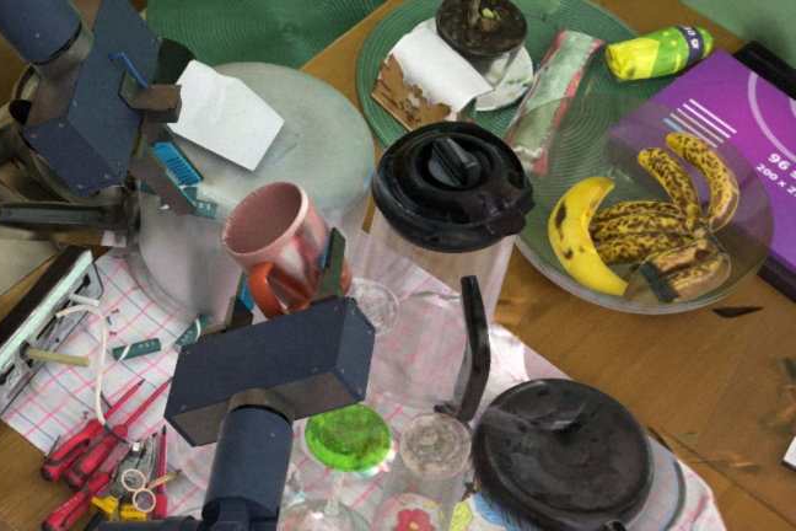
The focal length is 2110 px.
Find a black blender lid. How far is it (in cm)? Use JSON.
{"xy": [476, 176], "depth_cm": 188.1}
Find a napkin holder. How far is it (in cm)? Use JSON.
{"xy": [413, 84], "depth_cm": 227.9}
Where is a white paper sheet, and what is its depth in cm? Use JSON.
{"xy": [227, 110], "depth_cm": 201.6}
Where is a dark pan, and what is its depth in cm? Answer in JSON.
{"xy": [587, 460], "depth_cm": 200.1}
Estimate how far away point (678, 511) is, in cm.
201.5
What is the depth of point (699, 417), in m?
2.096
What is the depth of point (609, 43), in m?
2.437
